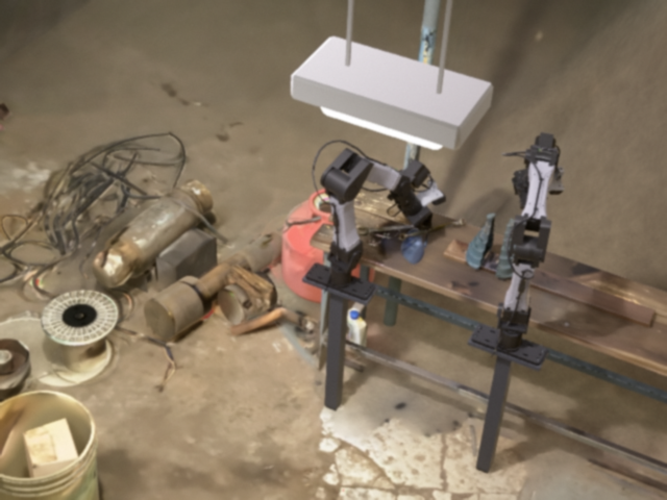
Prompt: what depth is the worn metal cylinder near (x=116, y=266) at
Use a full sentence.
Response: The worn metal cylinder near (x=116, y=266) lies at roughly 3.78 m from the camera.

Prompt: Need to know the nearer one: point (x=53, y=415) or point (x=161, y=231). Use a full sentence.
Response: Of point (x=53, y=415) and point (x=161, y=231), the camera is closer to point (x=53, y=415).

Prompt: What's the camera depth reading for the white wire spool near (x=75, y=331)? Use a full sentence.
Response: Seen from the camera, the white wire spool near (x=75, y=331) lies at a depth of 3.56 m.

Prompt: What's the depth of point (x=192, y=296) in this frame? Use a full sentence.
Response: The photo places point (x=192, y=296) at a depth of 3.78 m.

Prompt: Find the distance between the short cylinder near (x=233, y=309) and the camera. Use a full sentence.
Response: Looking through the camera, the short cylinder near (x=233, y=309) is about 3.84 m away.

